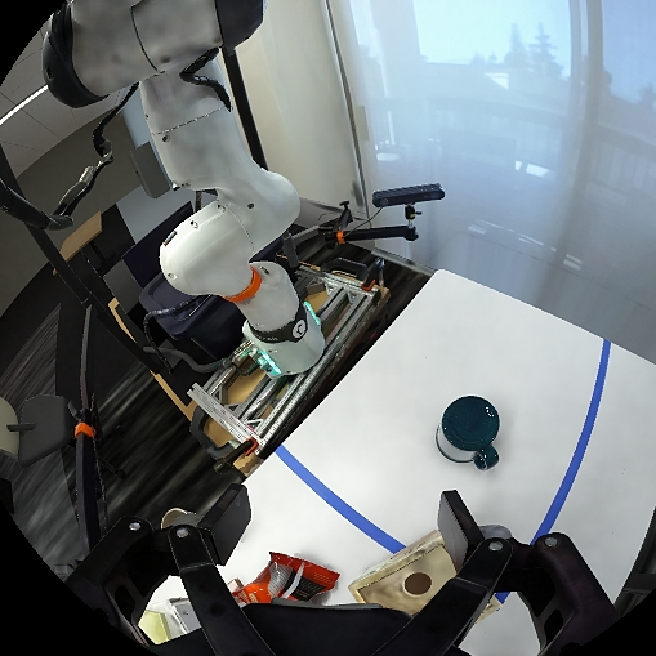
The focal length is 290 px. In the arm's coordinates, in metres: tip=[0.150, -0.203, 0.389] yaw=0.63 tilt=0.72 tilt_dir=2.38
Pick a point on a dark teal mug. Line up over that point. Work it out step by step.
Dark teal mug: at (476, 433)
Going straight down, the gripper lands at: (392, 508)
Offset right in the image ≈ 0.142 m
Offset up in the image ≈ 0.102 m
Image right, in the arm's axes = (cos(yaw), sin(yaw)) = (cos(0.63), sin(0.63)) = (0.808, 0.589)
Image up, in the arm's axes = (-sin(yaw), cos(yaw)) = (-0.589, 0.808)
Move = offset right × image right + offset up × image up = 0.142 × (0.808, 0.589) + 0.102 × (-0.589, 0.808) = (0.055, 0.166) m
Goal = tip + move = (0.150, -0.203) + (0.055, 0.166) = (0.205, -0.037) m
Length of the move = √(0.055² + 0.166²) = 0.175 m
Lined up already (within 0.02 m)? 0.175 ≥ 0.02, so no
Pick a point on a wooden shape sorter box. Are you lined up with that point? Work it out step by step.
Wooden shape sorter box: at (405, 558)
Going straight down, the gripper lands at: (392, 508)
Offset right in the image ≈ 0.022 m
Offset up in the image ≈ -0.075 m
Image right, in the arm's axes = (cos(yaw), sin(yaw)) = (cos(0.63), sin(0.63)) = (0.808, 0.589)
Image up, in the arm's axes = (-sin(yaw), cos(yaw)) = (-0.589, 0.808)
Move = offset right × image right + offset up × image up = 0.022 × (0.808, 0.589) + (-0.075) × (-0.589, 0.808) = (0.062, -0.048) m
Goal = tip + move = (0.150, -0.203) + (0.062, -0.048) = (0.212, -0.251) m
Length of the move = √(0.062² + (-0.048)²) = 0.078 m
Lined up (within 0.02 m)? 0.078 ≥ 0.02, so no
